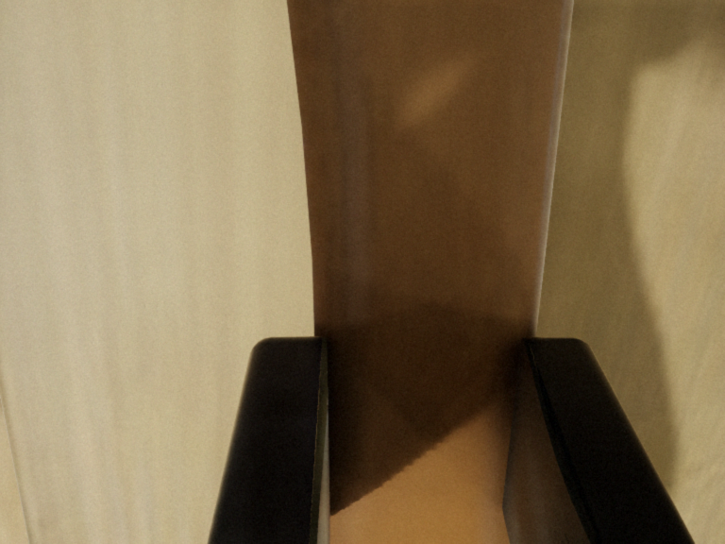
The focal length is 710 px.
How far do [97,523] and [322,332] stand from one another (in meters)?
0.141

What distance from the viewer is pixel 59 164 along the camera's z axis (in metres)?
0.136

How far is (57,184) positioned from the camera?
13.8cm

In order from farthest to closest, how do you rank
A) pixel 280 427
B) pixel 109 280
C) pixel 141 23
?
pixel 109 280 → pixel 141 23 → pixel 280 427

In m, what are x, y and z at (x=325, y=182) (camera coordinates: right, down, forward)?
(-0.003, -0.008, 0.061)

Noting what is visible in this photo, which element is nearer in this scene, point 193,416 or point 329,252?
point 329,252

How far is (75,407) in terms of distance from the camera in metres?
0.163

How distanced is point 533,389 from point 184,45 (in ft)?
0.313

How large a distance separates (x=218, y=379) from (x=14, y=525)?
88mm

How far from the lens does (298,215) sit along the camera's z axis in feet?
0.479

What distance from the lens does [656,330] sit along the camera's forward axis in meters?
0.169

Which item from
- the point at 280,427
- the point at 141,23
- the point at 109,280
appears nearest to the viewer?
the point at 280,427

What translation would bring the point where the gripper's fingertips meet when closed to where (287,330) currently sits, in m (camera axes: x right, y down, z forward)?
(-0.022, -0.002, 0.084)

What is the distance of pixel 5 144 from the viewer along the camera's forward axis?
0.133 m

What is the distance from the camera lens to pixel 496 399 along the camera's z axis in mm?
72

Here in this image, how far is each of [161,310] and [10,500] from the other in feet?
0.288

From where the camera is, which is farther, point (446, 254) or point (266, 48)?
point (266, 48)

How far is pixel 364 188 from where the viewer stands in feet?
0.198

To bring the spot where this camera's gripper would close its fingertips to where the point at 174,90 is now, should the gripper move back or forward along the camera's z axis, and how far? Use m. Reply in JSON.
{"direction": "forward", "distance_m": 0.057}

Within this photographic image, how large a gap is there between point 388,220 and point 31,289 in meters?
0.112

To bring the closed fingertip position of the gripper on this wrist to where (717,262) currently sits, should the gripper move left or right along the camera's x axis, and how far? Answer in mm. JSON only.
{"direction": "right", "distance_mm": 75}

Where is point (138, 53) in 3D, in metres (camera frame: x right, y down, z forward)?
(-0.040, -0.039, 0.128)

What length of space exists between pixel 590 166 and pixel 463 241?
9.4 cm

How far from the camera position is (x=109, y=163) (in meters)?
0.137

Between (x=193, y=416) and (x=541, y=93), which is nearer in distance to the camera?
(x=541, y=93)

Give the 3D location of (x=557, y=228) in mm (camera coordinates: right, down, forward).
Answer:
(42, -9, 153)

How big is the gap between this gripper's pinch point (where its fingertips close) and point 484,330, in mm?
14
